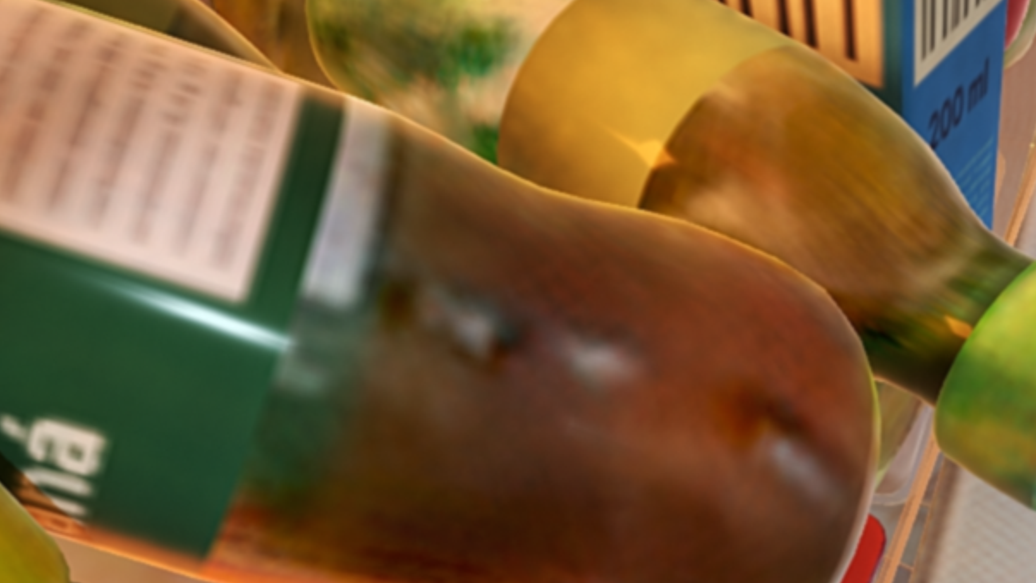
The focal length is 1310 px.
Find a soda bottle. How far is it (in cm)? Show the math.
Pixel: (602, 405)
Edge pixels: (140, 560), (297, 77)
Apparent size = √((297 - 140)² + (560 - 77)²) = 508 px
Physical size ≈ 4.8 cm
Depth = focal length · physical size / apparent size = 1310 · 4.8 / 508 = 12.4 cm
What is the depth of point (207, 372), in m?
0.11
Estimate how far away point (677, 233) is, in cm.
13.5
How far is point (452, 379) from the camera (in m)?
0.12
